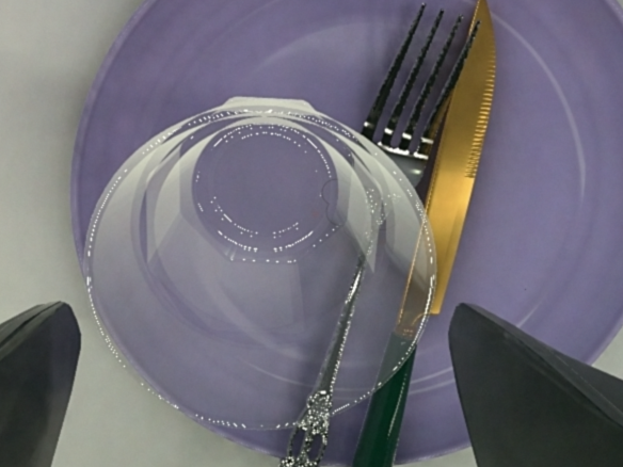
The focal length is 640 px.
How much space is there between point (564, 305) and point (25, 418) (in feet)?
0.654

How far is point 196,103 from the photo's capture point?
22.2 cm

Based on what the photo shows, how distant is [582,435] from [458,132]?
0.141 meters

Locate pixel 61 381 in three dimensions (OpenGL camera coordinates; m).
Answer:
(-0.055, -0.032, -0.136)

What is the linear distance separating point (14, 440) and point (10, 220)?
14.5 centimetres

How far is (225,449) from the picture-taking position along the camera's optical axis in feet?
0.908

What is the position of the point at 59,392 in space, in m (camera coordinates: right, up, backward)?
(-0.055, -0.035, -0.135)

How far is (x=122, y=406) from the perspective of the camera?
0.267 metres

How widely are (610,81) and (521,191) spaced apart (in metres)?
0.047

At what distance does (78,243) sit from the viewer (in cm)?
21.1

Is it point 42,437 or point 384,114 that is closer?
point 42,437

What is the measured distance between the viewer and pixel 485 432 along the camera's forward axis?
0.132 m

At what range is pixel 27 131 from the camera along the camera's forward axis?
0.743ft

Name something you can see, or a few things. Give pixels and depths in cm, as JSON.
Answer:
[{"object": "silver fork", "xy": [401, 158], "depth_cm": 23.0}, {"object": "clear glass", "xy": [217, 311], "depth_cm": 19.5}]

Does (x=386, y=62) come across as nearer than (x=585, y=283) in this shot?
Yes

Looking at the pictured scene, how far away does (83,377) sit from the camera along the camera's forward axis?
0.858 feet

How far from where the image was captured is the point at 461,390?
147mm
